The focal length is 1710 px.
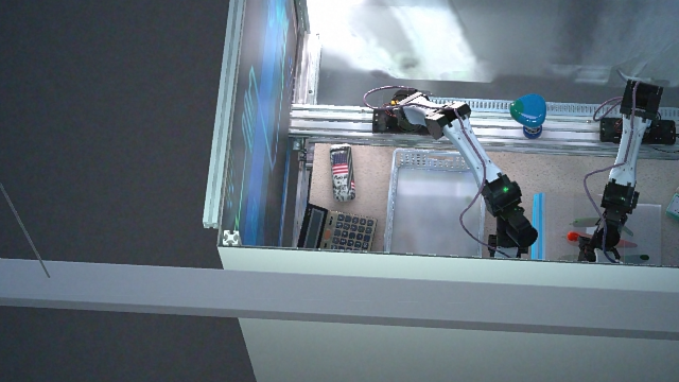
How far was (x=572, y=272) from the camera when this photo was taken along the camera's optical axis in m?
3.455

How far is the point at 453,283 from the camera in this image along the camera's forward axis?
107.86 inches

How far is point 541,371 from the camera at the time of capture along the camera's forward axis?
399.1 centimetres

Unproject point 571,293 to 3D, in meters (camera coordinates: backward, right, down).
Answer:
(-2.721, 0.369, 0.163)

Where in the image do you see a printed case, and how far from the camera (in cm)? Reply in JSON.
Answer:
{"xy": [337, 167], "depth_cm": 454.7}

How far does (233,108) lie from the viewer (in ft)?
11.929

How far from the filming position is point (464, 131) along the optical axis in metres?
4.155

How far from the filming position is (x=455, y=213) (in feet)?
14.758

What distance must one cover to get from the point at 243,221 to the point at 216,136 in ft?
1.000

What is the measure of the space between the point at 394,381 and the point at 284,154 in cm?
77.2

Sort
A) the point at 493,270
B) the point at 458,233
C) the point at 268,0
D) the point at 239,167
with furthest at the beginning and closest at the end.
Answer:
the point at 458,233 > the point at 268,0 > the point at 239,167 > the point at 493,270

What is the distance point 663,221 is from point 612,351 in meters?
0.721

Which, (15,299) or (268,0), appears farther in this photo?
(268,0)

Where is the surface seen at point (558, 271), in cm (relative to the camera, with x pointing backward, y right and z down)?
(-345.5, 44.3, 16.2)

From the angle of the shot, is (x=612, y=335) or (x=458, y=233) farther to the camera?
(x=458, y=233)

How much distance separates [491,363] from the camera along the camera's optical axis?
396.5 cm

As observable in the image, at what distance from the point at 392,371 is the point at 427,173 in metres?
0.690

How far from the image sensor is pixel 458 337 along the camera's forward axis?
150.91 inches
